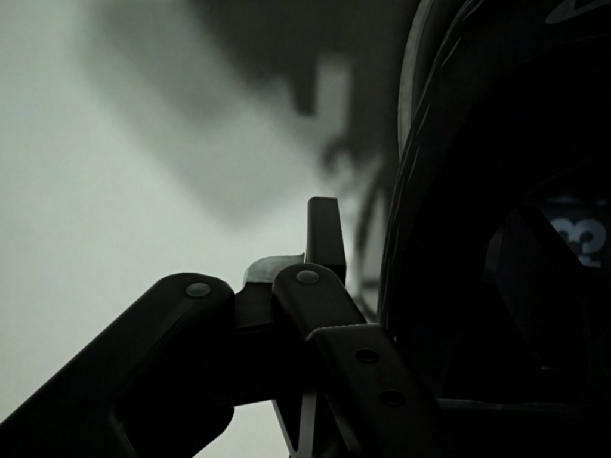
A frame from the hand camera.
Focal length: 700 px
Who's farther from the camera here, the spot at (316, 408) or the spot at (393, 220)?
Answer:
the spot at (393, 220)
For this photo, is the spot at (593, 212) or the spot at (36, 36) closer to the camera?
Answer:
the spot at (593, 212)
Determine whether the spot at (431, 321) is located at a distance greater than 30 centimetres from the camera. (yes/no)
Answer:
no
